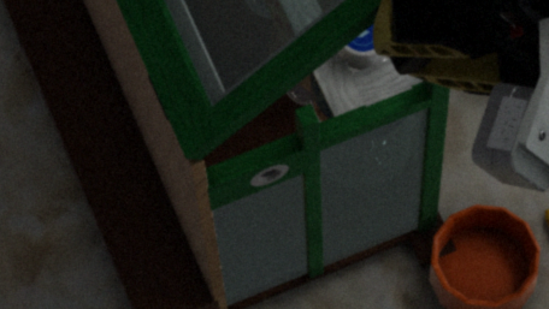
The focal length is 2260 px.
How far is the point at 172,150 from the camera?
4.344 feet

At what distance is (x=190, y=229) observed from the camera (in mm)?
1419

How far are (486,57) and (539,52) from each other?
7.2 centimetres

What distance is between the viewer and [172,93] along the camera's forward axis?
49.00 inches

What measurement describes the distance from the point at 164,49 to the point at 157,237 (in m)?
0.257

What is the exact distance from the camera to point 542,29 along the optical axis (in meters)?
1.082

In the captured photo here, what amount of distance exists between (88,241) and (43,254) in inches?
1.22

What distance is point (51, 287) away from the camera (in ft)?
4.964

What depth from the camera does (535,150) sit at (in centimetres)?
106.8

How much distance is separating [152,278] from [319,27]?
1.110 ft

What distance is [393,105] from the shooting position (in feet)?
4.274

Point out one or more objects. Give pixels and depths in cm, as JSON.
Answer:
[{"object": "green-framed box", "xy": [102, 65], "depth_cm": 153.0}]

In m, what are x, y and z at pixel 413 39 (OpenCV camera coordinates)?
(0.068, -0.057, 1.105)

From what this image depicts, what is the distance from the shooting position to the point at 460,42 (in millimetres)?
1095

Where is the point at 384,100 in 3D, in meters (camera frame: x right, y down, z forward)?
(0.064, -0.031, 1.304)
